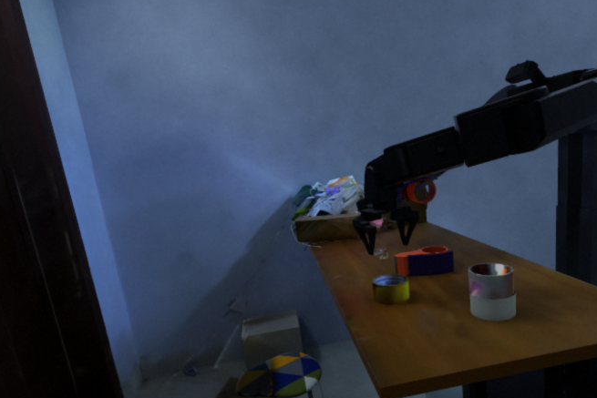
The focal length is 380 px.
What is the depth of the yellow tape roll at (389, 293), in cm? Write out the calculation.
Real size ~ 8.5 cm
Edges: (372, 290), (409, 287)
Size in the image = sqrt((409 - 372)**2 + (290 - 287)**2) = 37 px
Distance = focal length * real size / size in the image = 380 * 8.5 / 37 = 87.3 cm
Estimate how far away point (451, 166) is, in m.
0.77
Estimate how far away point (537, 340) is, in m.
0.67
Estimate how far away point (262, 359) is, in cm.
199.3
